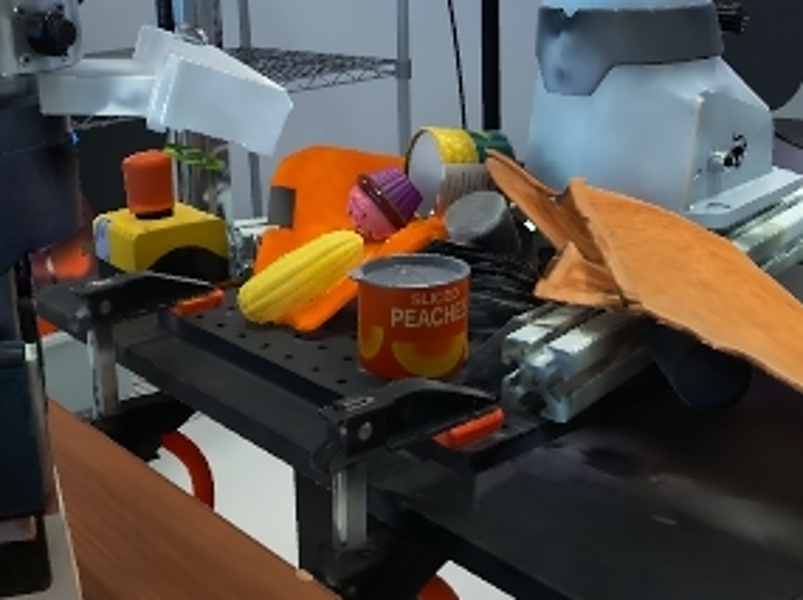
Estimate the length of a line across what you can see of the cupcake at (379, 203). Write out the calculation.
Physical size ≈ 5.3 cm
Endpoints: (346, 210), (422, 195)
Apparent size = √((422 - 346)² + (210 - 195)²) = 77 px
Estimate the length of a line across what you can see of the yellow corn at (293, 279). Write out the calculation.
Physical size ≈ 8.8 cm
Endpoints: (245, 312), (359, 236)
Apparent size = √((359 - 245)² + (312 - 236)²) = 137 px
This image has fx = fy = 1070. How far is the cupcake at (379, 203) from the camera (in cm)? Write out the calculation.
Depth = focal length · physical size / apparent size = 1070 · 5.3 / 77 = 73.6 cm
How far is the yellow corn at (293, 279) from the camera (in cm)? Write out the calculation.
Depth = focal length · physical size / apparent size = 1070 · 8.8 / 137 = 68.7 cm
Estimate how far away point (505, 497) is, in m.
0.51
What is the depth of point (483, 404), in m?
0.54
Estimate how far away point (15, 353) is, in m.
0.32
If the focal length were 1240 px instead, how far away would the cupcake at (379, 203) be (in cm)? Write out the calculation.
Depth = focal length · physical size / apparent size = 1240 · 5.3 / 77 = 85.4 cm
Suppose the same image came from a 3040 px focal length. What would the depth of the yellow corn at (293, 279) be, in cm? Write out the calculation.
Depth = focal length · physical size / apparent size = 3040 · 8.8 / 137 = 195.3 cm
